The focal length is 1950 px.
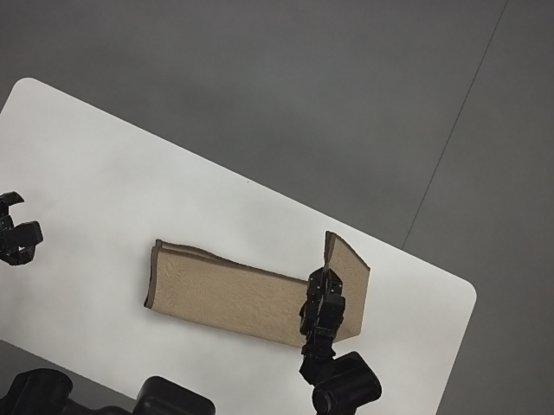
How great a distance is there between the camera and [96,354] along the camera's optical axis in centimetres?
435.1

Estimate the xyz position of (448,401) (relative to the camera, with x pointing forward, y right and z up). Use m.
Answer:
(5.389, 0.474, -0.536)

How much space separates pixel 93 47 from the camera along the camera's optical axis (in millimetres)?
5448

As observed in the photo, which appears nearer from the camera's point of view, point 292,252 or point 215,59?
point 292,252

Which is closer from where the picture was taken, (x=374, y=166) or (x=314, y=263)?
(x=314, y=263)

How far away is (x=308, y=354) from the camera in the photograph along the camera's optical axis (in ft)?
13.041

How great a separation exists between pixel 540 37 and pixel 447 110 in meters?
0.401

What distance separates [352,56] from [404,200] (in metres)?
0.452

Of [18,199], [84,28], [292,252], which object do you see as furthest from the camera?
[84,28]

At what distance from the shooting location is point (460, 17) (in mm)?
5786

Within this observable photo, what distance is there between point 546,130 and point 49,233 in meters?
1.889

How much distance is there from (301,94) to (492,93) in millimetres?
587

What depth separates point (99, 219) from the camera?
4449 mm

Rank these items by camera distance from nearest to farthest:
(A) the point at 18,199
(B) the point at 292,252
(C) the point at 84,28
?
(A) the point at 18,199, (B) the point at 292,252, (C) the point at 84,28

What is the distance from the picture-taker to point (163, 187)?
14.809 feet

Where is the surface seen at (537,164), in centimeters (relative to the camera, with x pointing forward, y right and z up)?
(569.8, 76.1, 12.5)

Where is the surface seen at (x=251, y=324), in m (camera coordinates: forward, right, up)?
(4.446, -0.058, -0.267)

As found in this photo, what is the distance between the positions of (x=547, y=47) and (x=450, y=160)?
50.5 cm

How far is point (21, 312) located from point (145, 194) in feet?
1.336

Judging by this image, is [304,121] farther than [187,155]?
Yes

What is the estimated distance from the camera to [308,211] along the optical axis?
4592 mm

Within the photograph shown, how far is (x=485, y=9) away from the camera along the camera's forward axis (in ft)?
19.088

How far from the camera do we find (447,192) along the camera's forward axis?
559.2 cm
